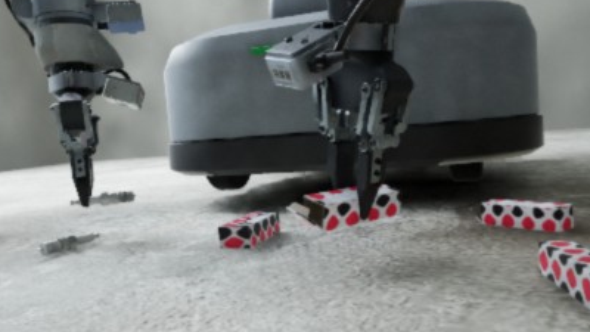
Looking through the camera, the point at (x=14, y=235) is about 29.6 inches away.
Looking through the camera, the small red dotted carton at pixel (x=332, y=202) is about 17.1 inches away.
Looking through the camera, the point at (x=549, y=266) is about 14.7 inches away.
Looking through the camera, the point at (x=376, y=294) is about 14.8 inches away.
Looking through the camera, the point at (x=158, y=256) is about 21.6 inches away.
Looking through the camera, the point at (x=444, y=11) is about 26.6 inches away.
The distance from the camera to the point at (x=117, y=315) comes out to 14.8 inches.
